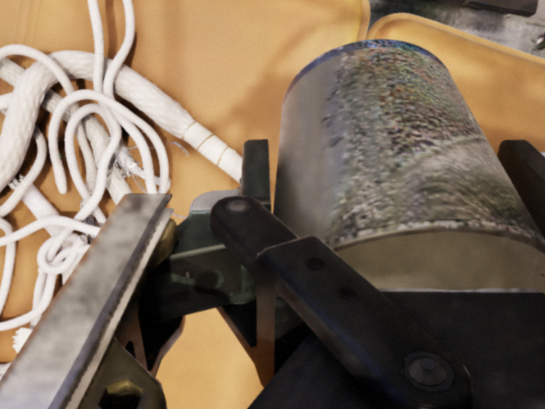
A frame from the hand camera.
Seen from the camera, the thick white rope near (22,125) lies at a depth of 35.7 centimeters.
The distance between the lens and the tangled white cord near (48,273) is 36.9 centimeters.
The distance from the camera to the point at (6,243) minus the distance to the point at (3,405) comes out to 31.0 centimeters.
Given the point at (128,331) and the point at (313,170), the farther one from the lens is the point at (313,170).
